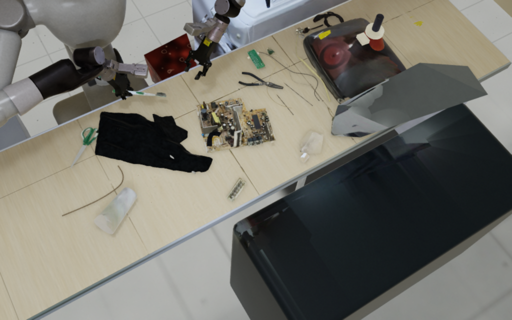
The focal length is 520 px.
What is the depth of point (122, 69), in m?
1.715
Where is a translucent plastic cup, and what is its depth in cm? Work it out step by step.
Location: (115, 213)
Edges: (101, 229), (129, 188)
Size in pixels = sqrt((129 - 101)**2 + (229 - 188)**2) = 50 px
Actual size ~ 16.0 cm
Distance = focal length * actual size / size in pixels = 520 * 16.0 / 50 = 166.4 cm
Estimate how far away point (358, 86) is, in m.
1.928
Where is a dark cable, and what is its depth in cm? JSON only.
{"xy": [321, 16], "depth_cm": 217.8}
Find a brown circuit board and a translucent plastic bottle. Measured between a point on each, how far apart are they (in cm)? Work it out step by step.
Brown circuit board: at (247, 132), depth ~ 190.8 cm
Translucent plastic bottle: at (306, 145), depth ~ 188.1 cm
Gap in the image plane ~ 21.7 cm
Depth gap = 190.8 - 188.1 = 2.7 cm
Total distance = sqrt(gap in the image plane**2 + depth gap**2) = sqrt(21.7**2 + 2.7**2) = 21.9 cm
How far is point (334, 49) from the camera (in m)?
1.964
